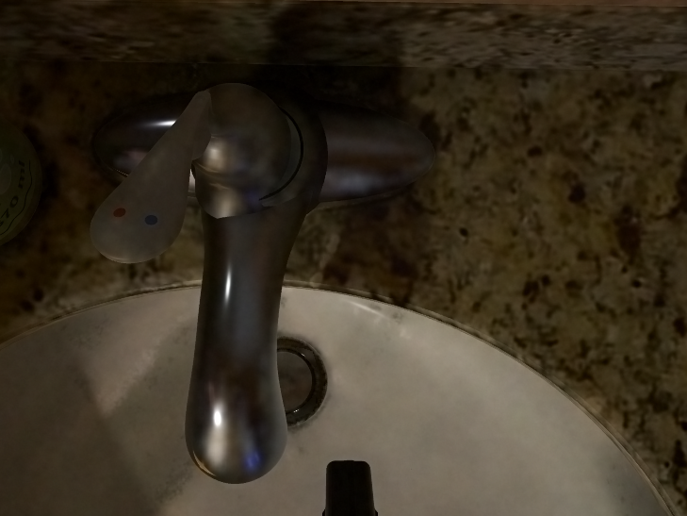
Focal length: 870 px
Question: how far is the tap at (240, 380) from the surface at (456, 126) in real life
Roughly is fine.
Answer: approx 17 centimeters

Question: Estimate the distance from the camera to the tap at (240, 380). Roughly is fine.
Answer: 32 centimeters or so.

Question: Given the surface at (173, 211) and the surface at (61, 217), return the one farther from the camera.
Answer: That would be the surface at (61, 217).

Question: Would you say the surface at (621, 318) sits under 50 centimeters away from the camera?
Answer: Yes

